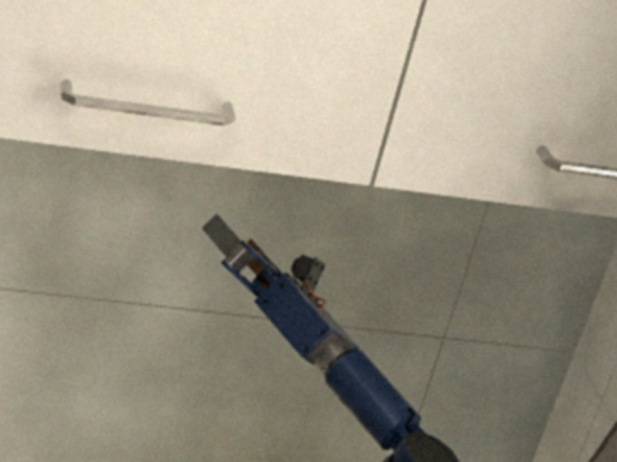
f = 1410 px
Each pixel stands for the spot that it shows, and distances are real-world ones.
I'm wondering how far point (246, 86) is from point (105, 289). around 0.54 meters
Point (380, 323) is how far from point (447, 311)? around 0.08 meters
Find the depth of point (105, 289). around 1.67 meters
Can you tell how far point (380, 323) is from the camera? around 1.76 meters
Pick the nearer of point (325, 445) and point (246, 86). point (246, 86)
